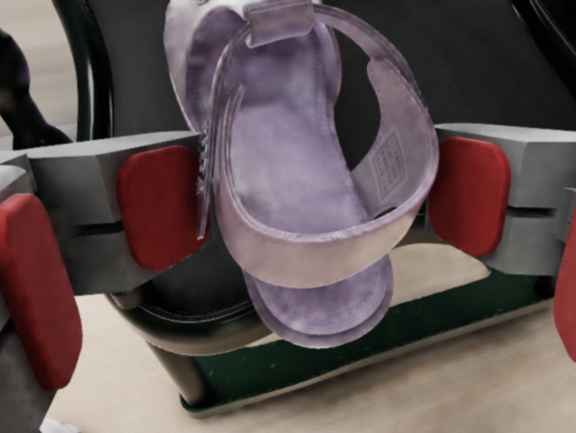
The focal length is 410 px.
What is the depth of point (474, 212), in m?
0.112
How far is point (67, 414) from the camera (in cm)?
25.3
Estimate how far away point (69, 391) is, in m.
0.263
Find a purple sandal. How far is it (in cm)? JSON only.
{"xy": [280, 193], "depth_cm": 15.1}
